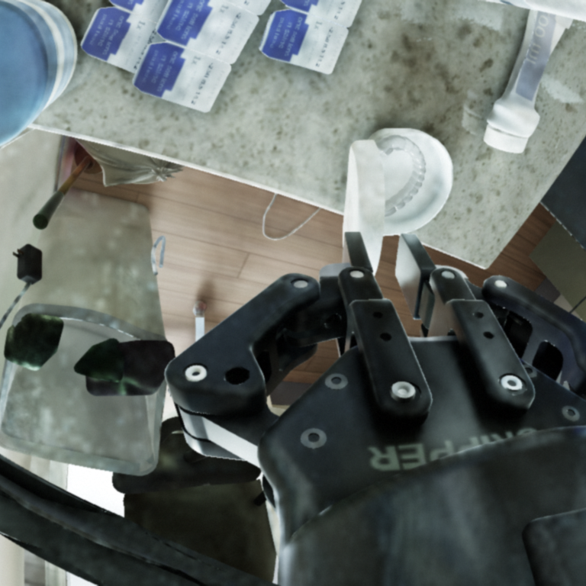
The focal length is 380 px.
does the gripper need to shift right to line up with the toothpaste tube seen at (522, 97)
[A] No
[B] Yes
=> [B] Yes
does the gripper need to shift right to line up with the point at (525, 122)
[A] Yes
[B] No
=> [A] Yes
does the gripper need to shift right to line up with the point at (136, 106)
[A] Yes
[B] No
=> [B] No
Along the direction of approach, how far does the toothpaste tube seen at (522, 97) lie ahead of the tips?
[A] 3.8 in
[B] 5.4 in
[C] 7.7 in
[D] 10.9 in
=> [A] 3.8 in
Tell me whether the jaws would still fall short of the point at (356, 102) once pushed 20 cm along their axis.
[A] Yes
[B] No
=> [B] No
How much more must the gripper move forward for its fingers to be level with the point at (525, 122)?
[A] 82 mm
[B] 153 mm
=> [A] 82 mm
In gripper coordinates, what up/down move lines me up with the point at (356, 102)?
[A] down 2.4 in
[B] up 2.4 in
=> [B] up 2.4 in
